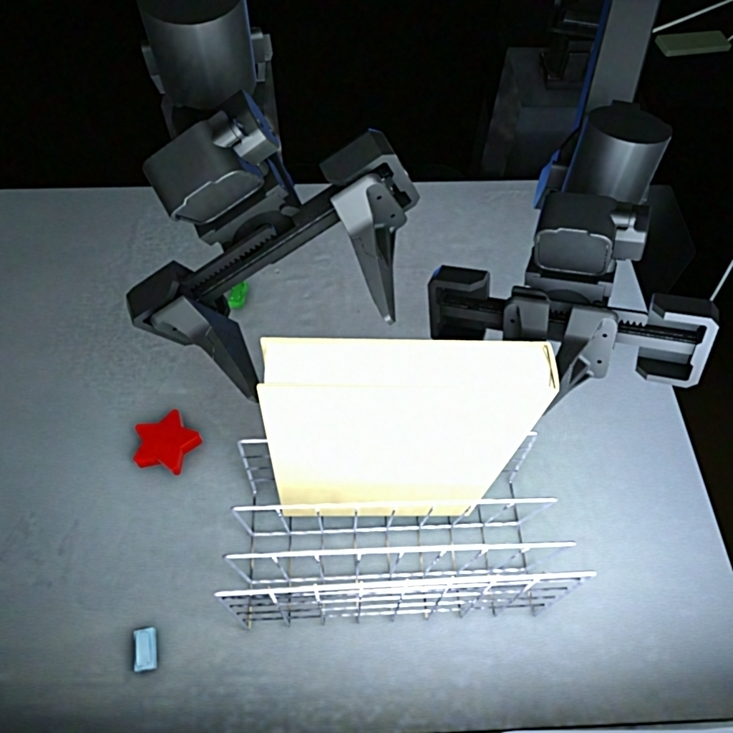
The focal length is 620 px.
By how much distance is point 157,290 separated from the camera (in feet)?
1.22

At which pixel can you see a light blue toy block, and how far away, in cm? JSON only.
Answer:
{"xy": [143, 650], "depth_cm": 49.4}

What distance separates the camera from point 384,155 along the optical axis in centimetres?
33.5

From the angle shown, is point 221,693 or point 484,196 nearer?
point 221,693

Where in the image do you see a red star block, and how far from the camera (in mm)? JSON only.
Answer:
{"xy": [170, 431], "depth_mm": 585}

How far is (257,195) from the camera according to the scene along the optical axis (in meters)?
0.36

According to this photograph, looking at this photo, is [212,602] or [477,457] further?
[212,602]

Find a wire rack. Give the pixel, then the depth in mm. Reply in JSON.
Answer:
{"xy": [307, 594], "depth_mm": 408}

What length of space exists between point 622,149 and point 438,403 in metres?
0.22

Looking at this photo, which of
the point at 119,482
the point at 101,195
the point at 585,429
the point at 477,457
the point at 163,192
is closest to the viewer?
the point at 163,192

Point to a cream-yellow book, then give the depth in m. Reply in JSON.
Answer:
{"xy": [477, 402], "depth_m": 0.348}

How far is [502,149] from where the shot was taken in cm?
97.5

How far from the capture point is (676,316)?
38.7cm

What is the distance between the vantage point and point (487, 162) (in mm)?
1079

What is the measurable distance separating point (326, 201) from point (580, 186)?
0.19 meters

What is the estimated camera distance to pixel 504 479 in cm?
58.7

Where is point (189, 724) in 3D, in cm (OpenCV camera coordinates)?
(-13.7, 27.7, 48.0)

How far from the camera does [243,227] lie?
1.250 feet

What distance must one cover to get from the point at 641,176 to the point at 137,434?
0.49 meters

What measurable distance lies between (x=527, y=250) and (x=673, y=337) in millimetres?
346

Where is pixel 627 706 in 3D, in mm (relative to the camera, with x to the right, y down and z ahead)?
(207, 270, 493)
